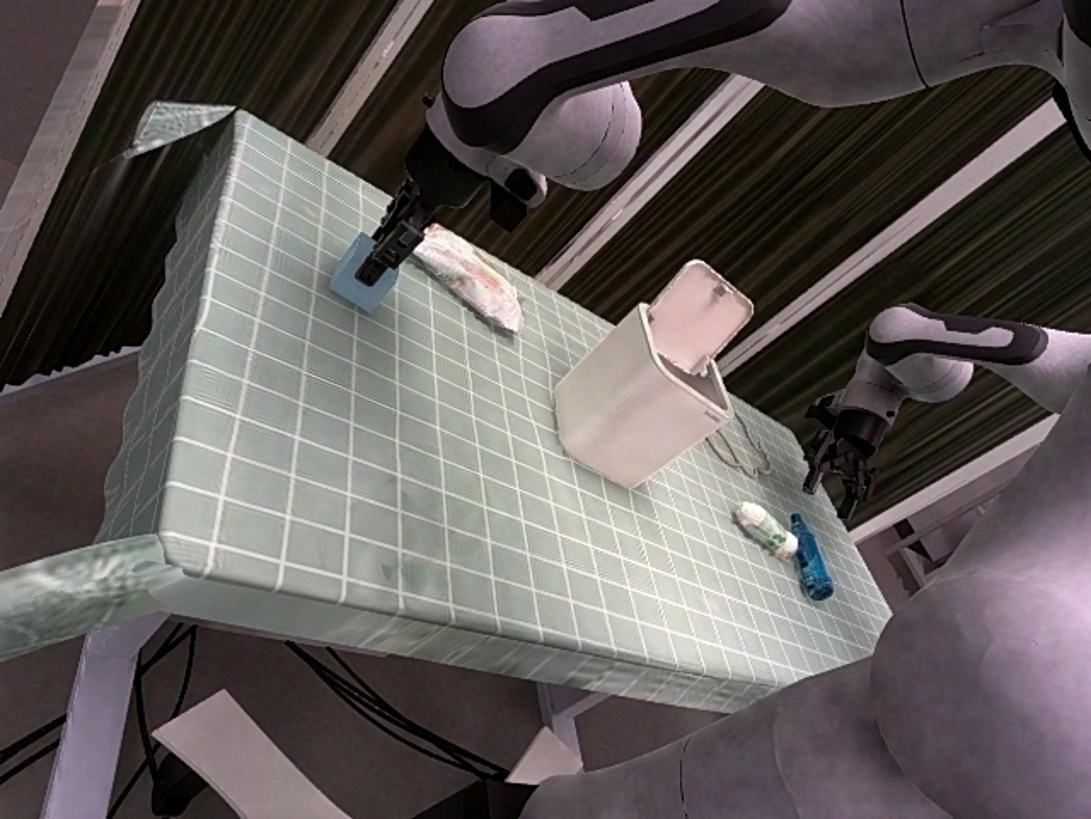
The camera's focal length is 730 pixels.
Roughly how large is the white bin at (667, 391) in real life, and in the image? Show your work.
Actual span: about 29.0 cm
Edge pixels: (583, 463), (748, 298)
Apparent span = sqrt((748 - 583)^2 + (463 - 298)^2) = 233 px
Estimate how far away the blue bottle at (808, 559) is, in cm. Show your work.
Actual span: about 13.3 cm
Edge pixels: (796, 523), (823, 600)
Apparent span = sqrt((823 - 796)^2 + (600 - 523)^2) = 82 px
Depth = focal length * actual span / apparent span = 730 * 13.3 / 82 = 118.4 cm
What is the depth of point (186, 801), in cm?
97.7
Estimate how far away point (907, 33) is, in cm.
42.1
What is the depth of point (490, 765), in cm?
140.1
